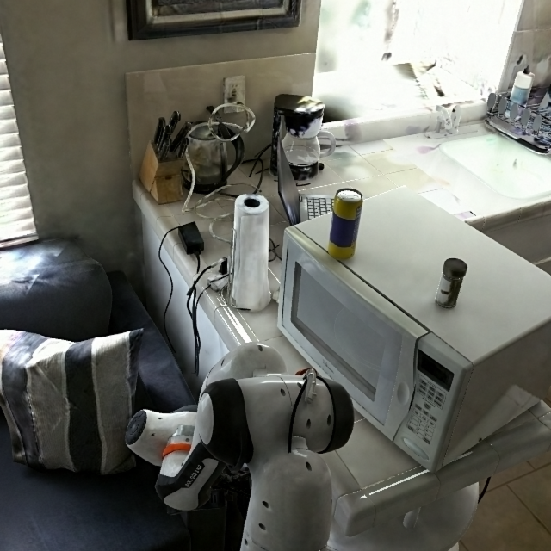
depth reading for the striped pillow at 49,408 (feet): 6
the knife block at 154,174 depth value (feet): 7
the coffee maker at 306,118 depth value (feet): 7
